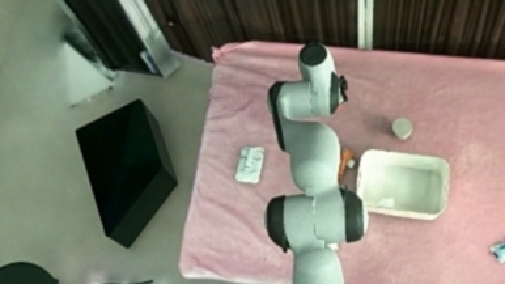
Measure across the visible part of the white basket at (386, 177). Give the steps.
Real size ≈ 24.6 cm
Edge pixels: (357, 178), (447, 190)
Apparent size = √((447 - 357)² + (190 - 178)²) = 91 px
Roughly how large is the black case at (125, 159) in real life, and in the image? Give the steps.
Real size ≈ 46.1 cm
Edge pixels: (109, 112), (147, 224)
Apparent size = √((147 - 109)² + (224 - 112)²) = 118 px
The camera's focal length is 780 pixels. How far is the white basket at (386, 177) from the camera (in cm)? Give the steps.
Distance from the camera = focal length × real size / apparent size = 780 × 24.6 / 91 = 210.9 cm
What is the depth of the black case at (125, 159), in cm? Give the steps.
Distance from the camera = focal length × real size / apparent size = 780 × 46.1 / 118 = 304.7 cm
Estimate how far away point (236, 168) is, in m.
2.305
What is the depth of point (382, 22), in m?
2.266
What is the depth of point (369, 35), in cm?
230.2
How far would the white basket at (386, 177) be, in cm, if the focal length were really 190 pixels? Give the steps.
Distance from the camera = focal length × real size / apparent size = 190 × 24.6 / 91 = 51.4 cm
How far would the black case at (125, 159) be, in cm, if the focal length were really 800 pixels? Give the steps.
Distance from the camera = focal length × real size / apparent size = 800 × 46.1 / 118 = 312.5 cm
